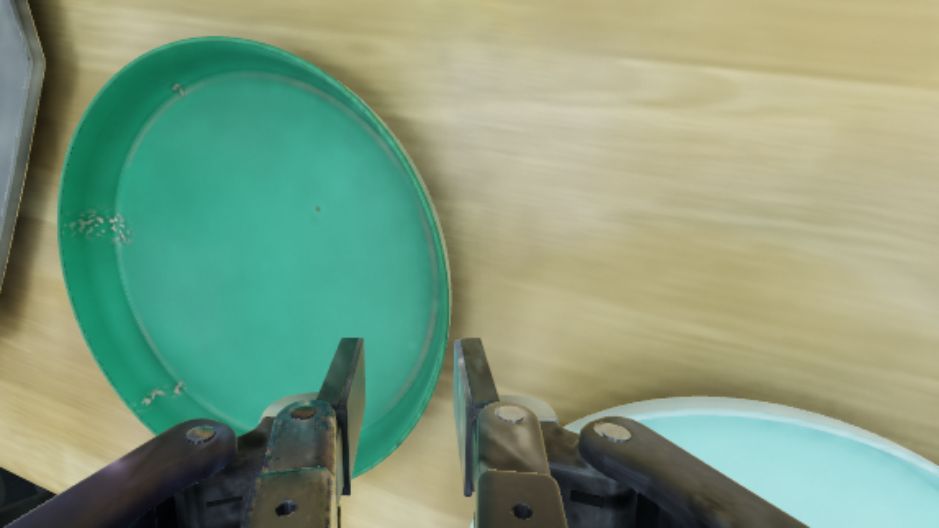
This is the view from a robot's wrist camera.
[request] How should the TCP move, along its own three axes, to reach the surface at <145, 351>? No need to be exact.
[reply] Move the gripper 0.13 m left, 0.04 m down and 0.10 m forward.
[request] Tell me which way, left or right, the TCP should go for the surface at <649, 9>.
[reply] right
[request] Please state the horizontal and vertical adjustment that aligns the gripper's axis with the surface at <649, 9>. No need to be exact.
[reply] In the end effector's frame, pointing the fingers straight at the surface at <649, 9> calls for a shift of 0.07 m right and 0.10 m up.
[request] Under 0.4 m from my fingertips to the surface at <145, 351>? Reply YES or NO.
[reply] YES
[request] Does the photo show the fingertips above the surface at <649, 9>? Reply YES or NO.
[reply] NO.
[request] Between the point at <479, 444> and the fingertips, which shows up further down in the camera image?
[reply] In the camera image, the point at <479, 444> appears further down.
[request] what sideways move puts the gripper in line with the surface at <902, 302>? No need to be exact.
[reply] Looks like 0.14 m right.
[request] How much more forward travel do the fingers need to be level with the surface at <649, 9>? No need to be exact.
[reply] Estimated 0.03 m.
